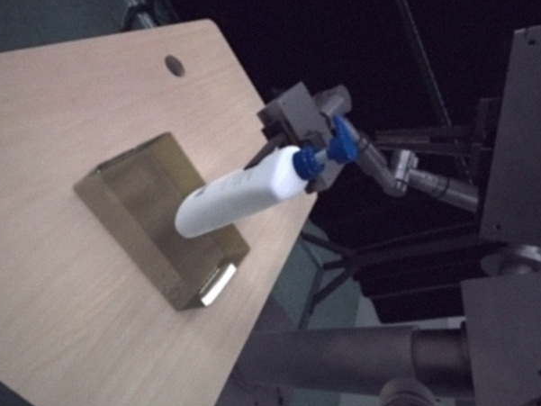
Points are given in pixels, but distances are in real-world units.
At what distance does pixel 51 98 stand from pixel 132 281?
0.29m

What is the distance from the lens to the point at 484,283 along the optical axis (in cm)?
65.2

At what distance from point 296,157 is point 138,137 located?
338mm

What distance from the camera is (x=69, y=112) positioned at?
457 millimetres

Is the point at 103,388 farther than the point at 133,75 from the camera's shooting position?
No

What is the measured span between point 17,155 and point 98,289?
204 mm

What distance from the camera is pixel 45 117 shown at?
1.409 feet

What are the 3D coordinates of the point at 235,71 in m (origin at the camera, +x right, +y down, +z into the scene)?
(-0.097, -0.364, 0.832)

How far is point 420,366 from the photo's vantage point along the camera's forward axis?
0.62m

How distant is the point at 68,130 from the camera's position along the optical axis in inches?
17.65

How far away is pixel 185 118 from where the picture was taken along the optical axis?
638 millimetres

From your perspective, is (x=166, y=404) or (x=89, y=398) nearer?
(x=89, y=398)

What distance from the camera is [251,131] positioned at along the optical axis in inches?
31.85

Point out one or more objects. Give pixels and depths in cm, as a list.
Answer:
- white pump bottle (249, 193): 34.5 cm
- translucent storage bin (161, 169): 46.2 cm

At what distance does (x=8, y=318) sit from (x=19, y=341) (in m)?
0.03

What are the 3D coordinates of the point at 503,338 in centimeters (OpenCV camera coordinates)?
(42.9, 25.0, 54.1)

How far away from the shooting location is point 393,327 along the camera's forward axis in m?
0.72
